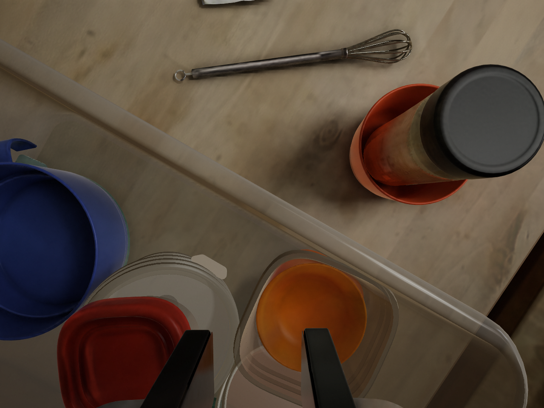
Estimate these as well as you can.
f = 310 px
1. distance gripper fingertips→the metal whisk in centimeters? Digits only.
21.7
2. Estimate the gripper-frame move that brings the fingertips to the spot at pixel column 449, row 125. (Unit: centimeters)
right: 8.0, up: 7.7, forward: 4.7
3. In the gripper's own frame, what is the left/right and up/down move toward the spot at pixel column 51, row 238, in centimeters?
left: 15.9, up: 1.2
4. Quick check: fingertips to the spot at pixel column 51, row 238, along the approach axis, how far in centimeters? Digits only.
14.0
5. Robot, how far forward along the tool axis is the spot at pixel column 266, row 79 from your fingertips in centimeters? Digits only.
16.0
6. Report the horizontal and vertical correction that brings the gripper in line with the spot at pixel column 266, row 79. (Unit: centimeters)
right: 0.0, up: 13.3
